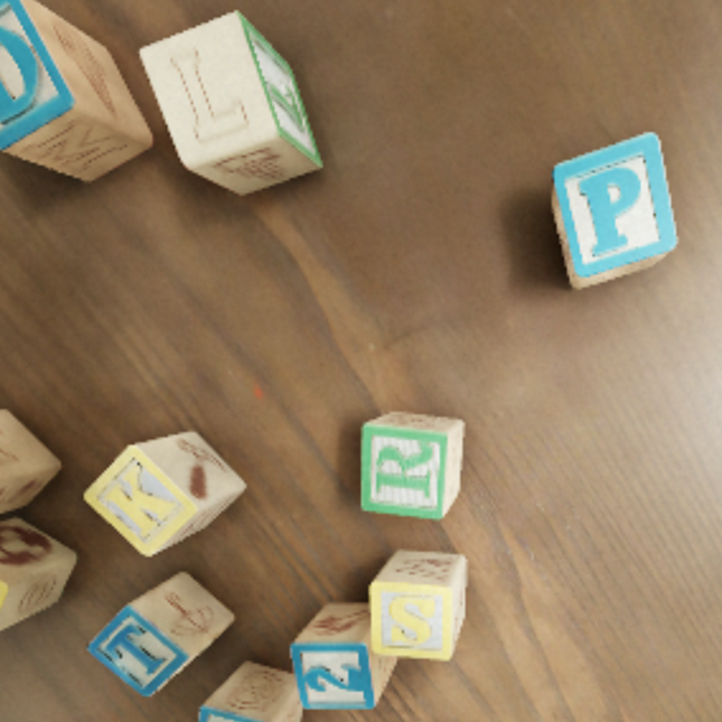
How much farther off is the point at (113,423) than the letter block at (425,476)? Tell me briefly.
Roughly 77 millimetres farther from the camera.
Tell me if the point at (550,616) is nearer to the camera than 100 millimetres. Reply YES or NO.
NO
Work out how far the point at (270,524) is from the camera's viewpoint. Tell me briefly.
220 millimetres.
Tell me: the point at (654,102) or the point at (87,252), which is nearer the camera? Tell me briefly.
The nearer one is the point at (654,102).
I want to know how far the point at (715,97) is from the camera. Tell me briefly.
The depth is 159 millimetres.
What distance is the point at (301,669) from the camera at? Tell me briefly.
Close to 184 millimetres.
